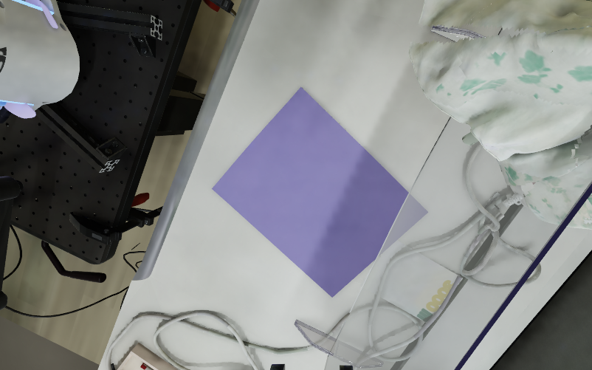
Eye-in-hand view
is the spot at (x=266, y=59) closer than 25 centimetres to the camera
no
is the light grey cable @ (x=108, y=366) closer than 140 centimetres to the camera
yes
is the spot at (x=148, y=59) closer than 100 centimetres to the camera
yes
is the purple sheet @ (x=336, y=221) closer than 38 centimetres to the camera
no
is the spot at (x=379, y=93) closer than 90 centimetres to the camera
yes
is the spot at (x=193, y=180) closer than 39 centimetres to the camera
no
